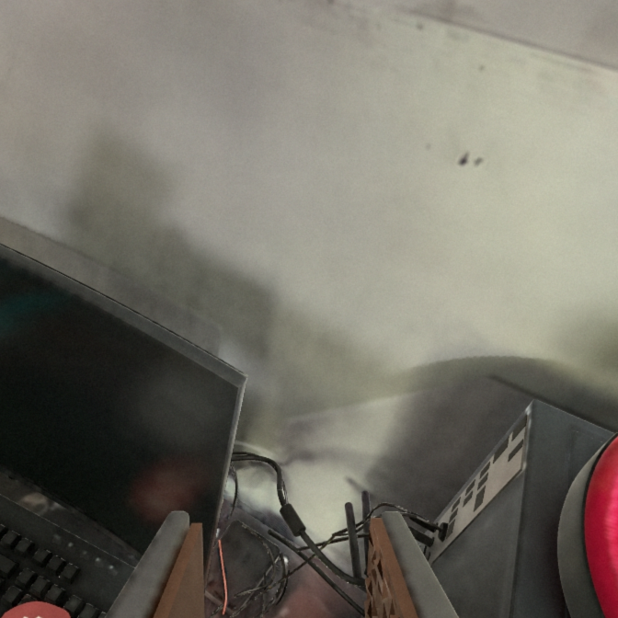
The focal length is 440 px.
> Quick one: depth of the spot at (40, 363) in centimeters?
34.6 centimetres.
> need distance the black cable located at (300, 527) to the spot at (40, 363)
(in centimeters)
26.1 centimetres.
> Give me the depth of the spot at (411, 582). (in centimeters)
6.4 centimetres.
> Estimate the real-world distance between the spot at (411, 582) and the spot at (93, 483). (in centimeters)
44.4 centimetres.
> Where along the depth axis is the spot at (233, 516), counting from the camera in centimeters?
58.9 centimetres.
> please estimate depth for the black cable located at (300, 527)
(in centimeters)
38.7 centimetres.
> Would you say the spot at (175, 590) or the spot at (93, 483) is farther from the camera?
The spot at (93, 483).
